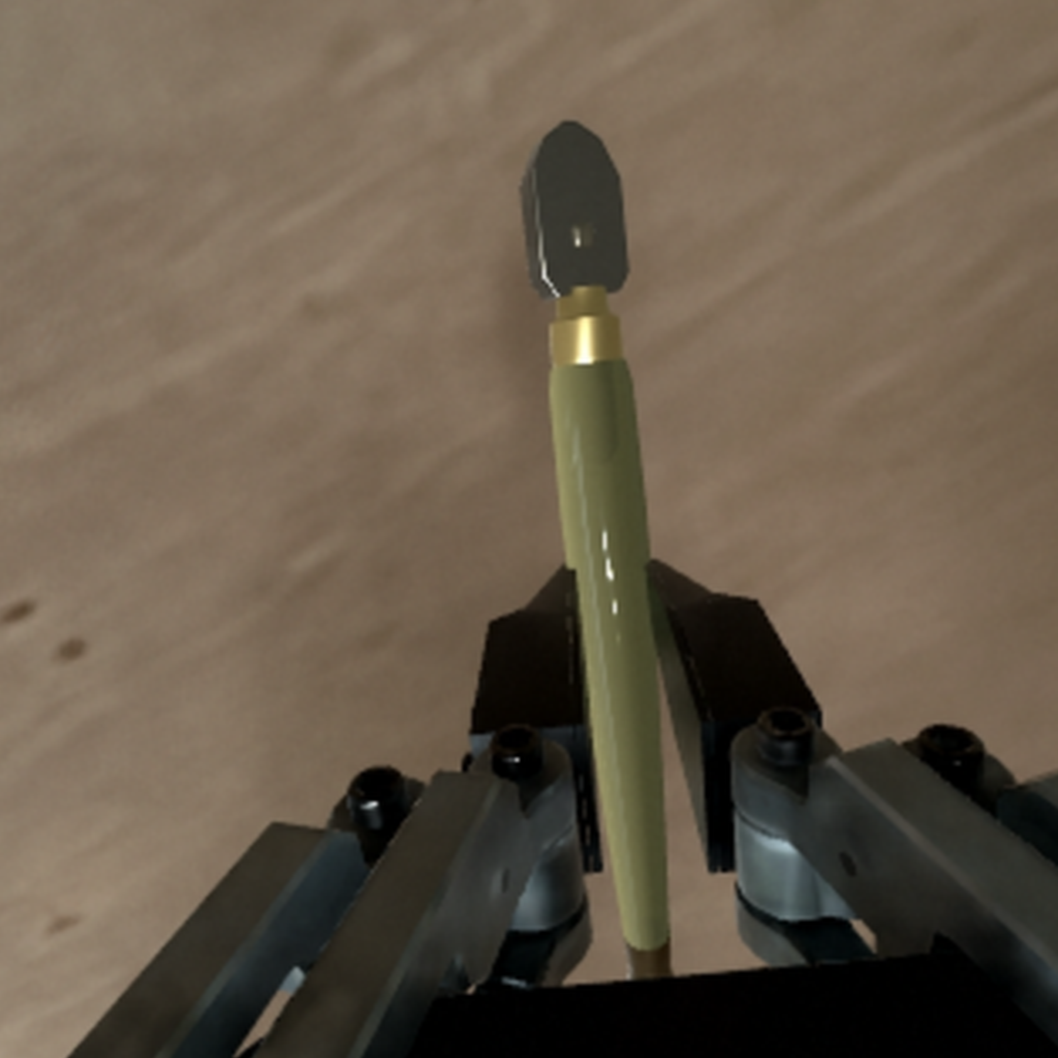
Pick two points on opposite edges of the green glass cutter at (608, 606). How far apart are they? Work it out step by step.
Real size ~ 14.6 cm
Edge pixels: (564, 121), (640, 949)
Size in the image = sqrt((640 - 564)**2 + (949 - 121)**2) = 831 px
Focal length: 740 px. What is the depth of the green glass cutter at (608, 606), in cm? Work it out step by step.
Distance from the camera = focal length * real size / size in the image = 740 * 14.6 / 831 = 13.0 cm
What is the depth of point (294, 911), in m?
0.051
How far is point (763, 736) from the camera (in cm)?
6.7
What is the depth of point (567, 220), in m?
0.118
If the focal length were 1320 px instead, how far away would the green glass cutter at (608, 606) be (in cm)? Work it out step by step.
Distance from the camera = focal length * real size / size in the image = 1320 * 14.6 / 831 = 23.2 cm
